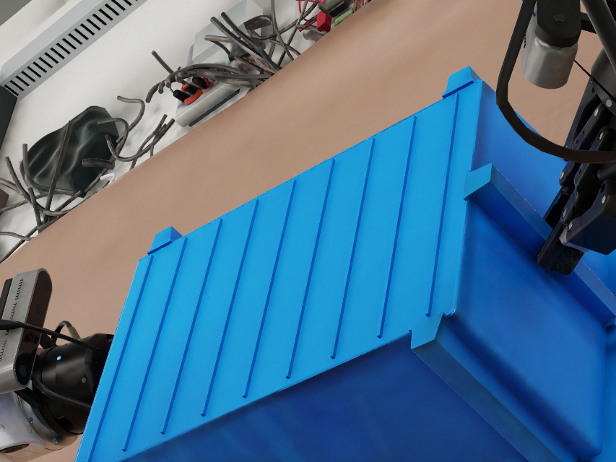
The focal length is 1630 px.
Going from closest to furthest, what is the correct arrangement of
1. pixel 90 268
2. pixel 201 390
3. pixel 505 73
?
pixel 505 73, pixel 201 390, pixel 90 268

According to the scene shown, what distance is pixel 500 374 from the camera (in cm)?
93.8

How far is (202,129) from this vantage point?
174.1 cm

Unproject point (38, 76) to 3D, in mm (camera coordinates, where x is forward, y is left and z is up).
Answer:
(2269, 375, 216)

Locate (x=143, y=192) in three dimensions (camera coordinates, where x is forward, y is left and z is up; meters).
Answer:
(1.763, 0.178, 0.042)

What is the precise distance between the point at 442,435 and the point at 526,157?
0.197m

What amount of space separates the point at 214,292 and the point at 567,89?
35.2 cm

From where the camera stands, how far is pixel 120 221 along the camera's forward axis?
1.764 metres

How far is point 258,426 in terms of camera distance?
3.306 feet

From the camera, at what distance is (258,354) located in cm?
102.6

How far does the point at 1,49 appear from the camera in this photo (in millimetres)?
2515

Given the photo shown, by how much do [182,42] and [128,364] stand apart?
90.6 cm

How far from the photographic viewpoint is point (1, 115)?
2252mm

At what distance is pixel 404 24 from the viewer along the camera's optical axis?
1540 millimetres

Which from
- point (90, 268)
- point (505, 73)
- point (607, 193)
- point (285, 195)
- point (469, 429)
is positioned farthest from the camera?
point (90, 268)

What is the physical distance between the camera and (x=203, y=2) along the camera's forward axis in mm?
2007

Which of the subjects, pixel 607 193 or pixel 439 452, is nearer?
pixel 607 193

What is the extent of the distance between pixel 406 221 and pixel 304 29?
702 mm

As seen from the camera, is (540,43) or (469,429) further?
(469,429)

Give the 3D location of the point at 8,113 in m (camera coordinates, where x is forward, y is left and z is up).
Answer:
(2.265, 0.417, 0.163)

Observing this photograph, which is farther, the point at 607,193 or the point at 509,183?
the point at 509,183

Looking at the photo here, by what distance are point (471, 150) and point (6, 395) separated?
1.623ft

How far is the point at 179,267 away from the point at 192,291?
4.2 cm
